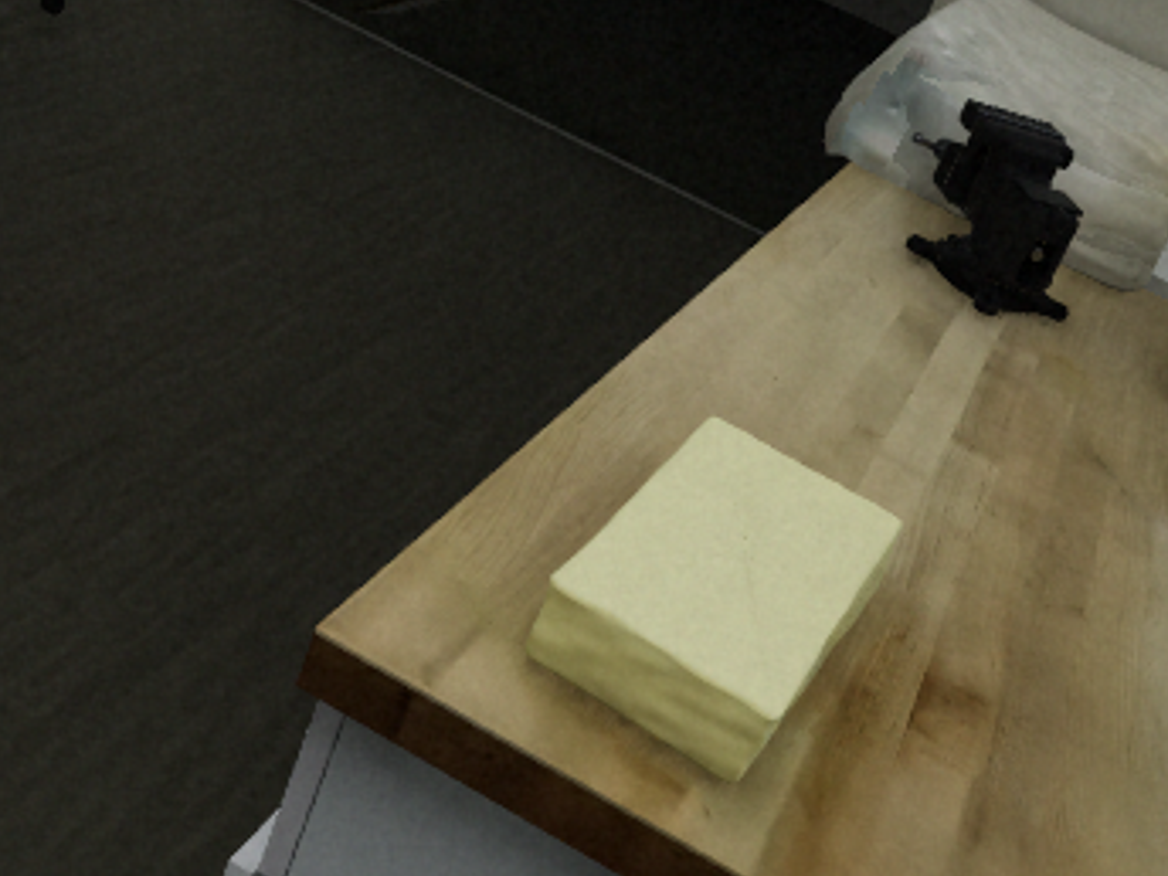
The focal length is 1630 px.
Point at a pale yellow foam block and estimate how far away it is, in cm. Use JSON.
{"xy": [735, 646], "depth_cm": 80.7}
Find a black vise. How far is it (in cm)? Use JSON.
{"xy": [1030, 229], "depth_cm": 149.0}
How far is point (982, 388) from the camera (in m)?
1.366
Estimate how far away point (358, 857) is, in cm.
86.0
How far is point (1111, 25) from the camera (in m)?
2.213
